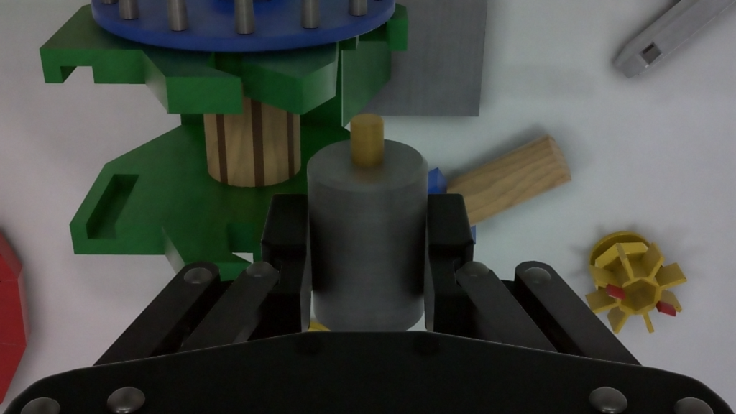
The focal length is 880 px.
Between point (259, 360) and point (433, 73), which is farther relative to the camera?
point (433, 73)

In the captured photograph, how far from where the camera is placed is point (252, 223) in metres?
0.203

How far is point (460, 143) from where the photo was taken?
335 millimetres

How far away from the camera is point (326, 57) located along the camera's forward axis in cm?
17.9

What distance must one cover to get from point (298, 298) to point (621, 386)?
0.053 metres

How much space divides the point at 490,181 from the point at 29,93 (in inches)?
6.78

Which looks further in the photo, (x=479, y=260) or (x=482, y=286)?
(x=479, y=260)

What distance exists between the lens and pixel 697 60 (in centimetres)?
32.0

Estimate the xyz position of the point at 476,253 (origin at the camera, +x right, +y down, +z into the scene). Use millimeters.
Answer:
(44, 19, 358)

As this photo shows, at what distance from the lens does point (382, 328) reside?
16.4 cm

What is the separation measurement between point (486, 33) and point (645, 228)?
10.6 centimetres

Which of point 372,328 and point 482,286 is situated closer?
point 482,286

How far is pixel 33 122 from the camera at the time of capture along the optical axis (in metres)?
0.330

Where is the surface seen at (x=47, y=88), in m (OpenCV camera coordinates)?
(-0.117, -0.044, 0.324)

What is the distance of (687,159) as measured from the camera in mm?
339

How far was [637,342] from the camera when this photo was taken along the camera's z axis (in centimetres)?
38.0

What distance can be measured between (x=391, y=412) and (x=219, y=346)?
2.7 cm
